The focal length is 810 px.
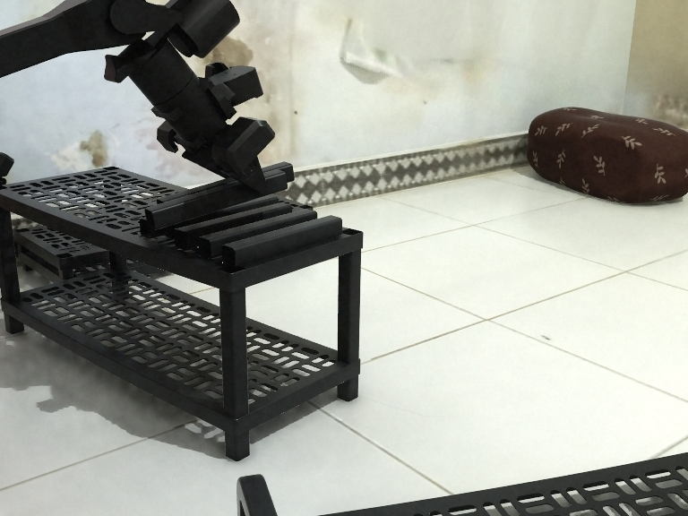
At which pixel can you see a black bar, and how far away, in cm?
(154, 213), 87.3 cm

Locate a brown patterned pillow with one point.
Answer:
(634, 147)

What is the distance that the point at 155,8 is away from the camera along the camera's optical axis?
0.803m

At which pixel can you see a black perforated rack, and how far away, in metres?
(578, 478), 0.847 metres

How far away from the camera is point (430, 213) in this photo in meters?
1.971

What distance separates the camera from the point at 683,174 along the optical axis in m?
2.036

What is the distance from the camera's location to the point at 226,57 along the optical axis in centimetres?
175.5

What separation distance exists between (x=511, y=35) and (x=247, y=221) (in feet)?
5.226

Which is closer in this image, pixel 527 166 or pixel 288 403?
pixel 288 403

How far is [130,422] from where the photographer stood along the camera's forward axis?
1.012 m

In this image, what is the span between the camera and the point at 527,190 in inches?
87.15

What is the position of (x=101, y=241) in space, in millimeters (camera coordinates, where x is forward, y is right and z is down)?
(1012, -303, -21)

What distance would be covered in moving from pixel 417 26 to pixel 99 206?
4.011ft

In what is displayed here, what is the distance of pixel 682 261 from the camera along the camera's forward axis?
1648 millimetres

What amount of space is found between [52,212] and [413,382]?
0.543 m

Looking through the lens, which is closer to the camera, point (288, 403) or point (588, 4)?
point (288, 403)

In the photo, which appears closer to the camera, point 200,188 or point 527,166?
point 200,188

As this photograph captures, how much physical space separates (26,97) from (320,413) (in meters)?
0.882

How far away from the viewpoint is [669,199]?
6.868 ft

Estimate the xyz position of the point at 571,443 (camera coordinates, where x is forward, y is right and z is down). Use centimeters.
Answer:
(97.7, 27.5, 22.4)
